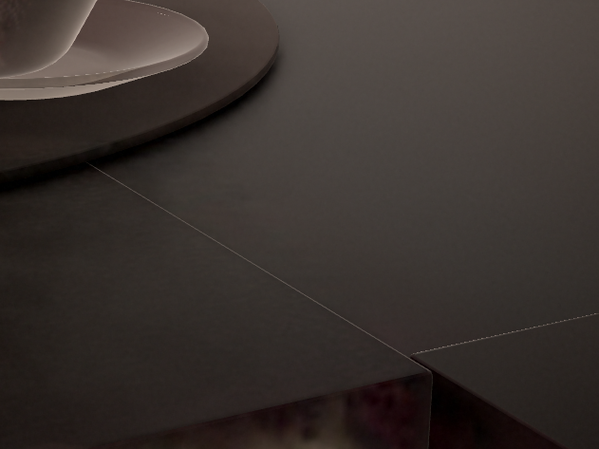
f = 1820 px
the spot at pixel column 551, row 167 further than 300 millimeters from cam
yep
How far is the spot at pixel column 75, row 345 to the spot at pixel column 22, row 227? Tell me briefly.
~61 millimeters
The spot at pixel column 568, row 133 vs the spot at pixel column 285, row 230: how much deeper into the scene is the first? Tell me briefly.
About 74 millimeters.
Tell me the distance from the viewpoint to the spot at pixel column 186, row 430. Answer in a sentence.
That's 272 millimeters.
Which of the two, the spot at pixel column 75, row 345 or the spot at pixel column 22, row 227, is further from the camera? Answer in a sentence.
I'd go with the spot at pixel column 22, row 227.
